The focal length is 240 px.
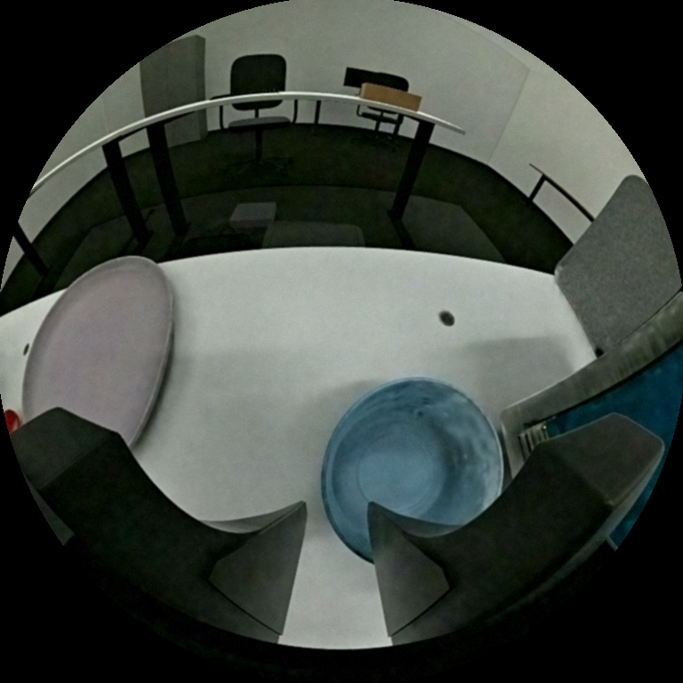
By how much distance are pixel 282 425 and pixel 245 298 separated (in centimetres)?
12.5

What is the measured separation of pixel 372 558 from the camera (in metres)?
0.08

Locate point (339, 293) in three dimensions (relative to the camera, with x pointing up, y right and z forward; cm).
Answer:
(4.7, -0.2, 23.1)

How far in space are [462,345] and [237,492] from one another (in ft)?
0.79

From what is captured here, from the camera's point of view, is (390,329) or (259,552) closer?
(259,552)

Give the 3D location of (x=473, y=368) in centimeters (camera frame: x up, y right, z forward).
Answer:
(-2.7, 13.2, 21.1)

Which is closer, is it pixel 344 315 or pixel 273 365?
pixel 273 365

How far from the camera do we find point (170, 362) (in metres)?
0.17

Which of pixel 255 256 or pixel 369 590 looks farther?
pixel 255 256

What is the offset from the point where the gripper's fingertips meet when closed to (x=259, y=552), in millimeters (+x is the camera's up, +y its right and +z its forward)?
(33, -18, -62)

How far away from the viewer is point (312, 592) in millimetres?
100

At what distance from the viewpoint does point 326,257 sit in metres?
0.26

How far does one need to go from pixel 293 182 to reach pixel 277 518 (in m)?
1.96

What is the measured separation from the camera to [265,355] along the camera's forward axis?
7.40 inches

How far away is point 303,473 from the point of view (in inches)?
5.81

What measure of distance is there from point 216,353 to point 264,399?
2.33 inches

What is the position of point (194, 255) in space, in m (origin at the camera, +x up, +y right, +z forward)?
(0.351, -0.602, 0.801)

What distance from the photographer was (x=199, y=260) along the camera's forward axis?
23.1cm

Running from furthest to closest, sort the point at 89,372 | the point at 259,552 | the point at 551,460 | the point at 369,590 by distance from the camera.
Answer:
the point at 89,372 > the point at 369,590 > the point at 259,552 > the point at 551,460

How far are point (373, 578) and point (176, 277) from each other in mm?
337

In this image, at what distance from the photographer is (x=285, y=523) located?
0.209 feet

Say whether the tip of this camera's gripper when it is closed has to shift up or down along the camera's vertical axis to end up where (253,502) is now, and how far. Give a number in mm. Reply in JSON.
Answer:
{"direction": "down", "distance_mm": 26}

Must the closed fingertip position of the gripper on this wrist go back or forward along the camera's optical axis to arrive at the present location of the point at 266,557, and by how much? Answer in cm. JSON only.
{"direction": "back", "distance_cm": 5.8}

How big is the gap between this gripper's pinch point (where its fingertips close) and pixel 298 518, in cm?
2.9

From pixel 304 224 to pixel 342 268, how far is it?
86.2 cm

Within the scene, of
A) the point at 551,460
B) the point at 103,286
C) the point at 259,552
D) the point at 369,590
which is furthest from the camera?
the point at 103,286

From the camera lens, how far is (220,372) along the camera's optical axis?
6.87 inches
